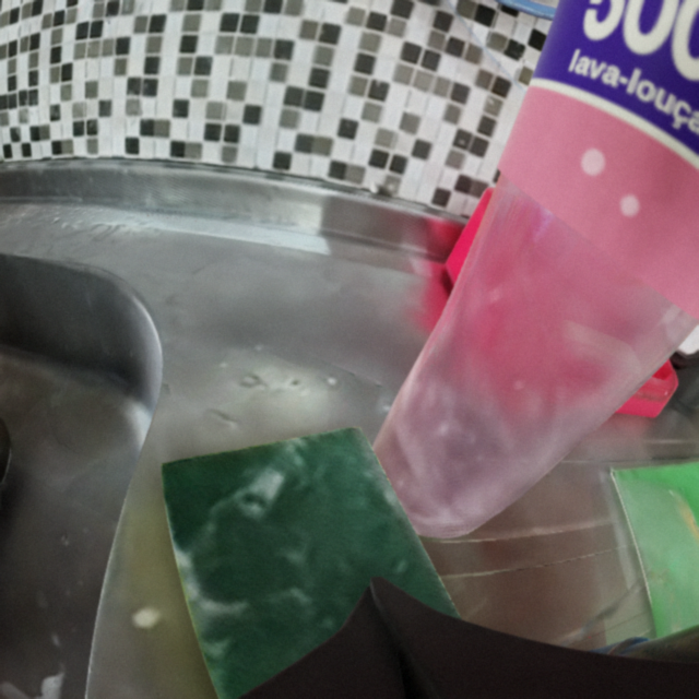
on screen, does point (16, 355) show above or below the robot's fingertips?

Point (16, 355) appears above the robot's fingertips in the picture.

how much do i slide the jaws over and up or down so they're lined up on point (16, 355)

Move 30.2 cm left and 6.5 cm up to align with point (16, 355).

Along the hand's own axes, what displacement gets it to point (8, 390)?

Approximately 29.3 cm left, 3.5 cm up and 13.5 cm forward.

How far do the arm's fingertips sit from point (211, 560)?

The gap is 4.7 cm.

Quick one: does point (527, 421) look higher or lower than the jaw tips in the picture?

In the picture, point (527, 421) appears higher than the jaw tips.

